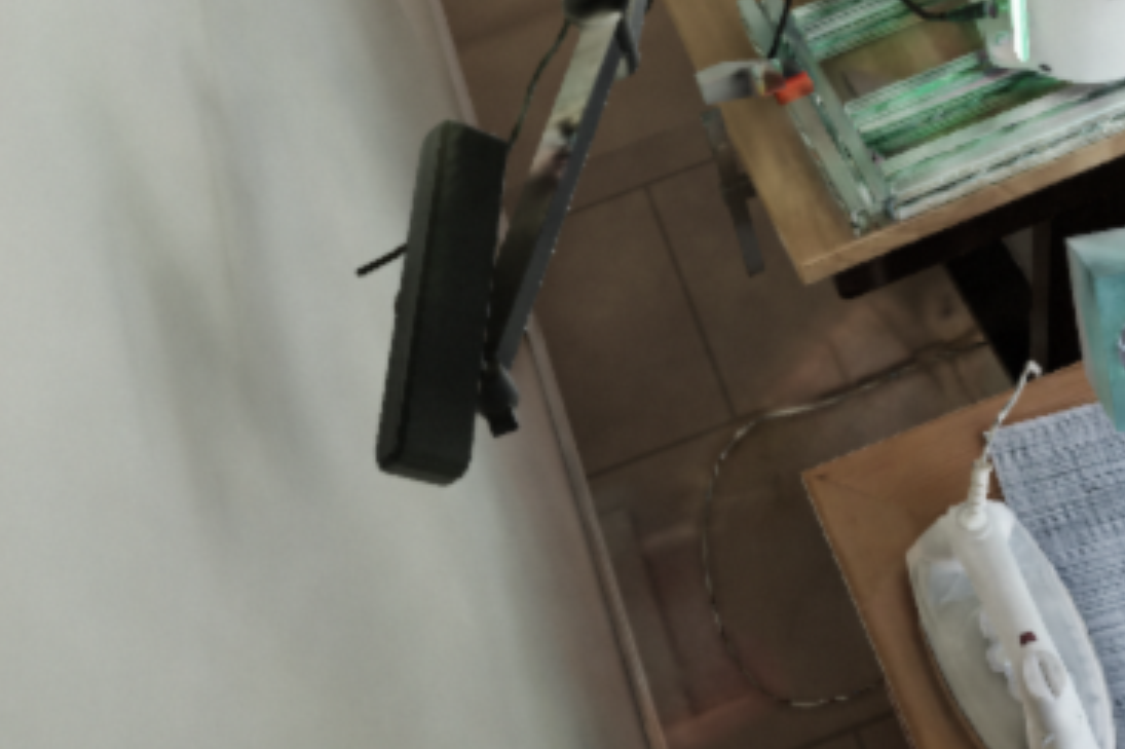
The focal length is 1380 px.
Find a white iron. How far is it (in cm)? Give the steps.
Pixel: (966, 565)
Opposite edges: (949, 701), (1087, 631)
Apparent span = sqrt((1087 - 949)^2 + (701 - 631)^2) = 155 px
Actual span ≈ 11.3 cm
Distance from the camera = focal length * actual span / apparent span = 1380 * 11.3 / 155 = 100.6 cm
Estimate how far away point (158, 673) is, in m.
0.500
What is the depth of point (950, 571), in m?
1.013
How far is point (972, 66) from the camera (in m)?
1.176
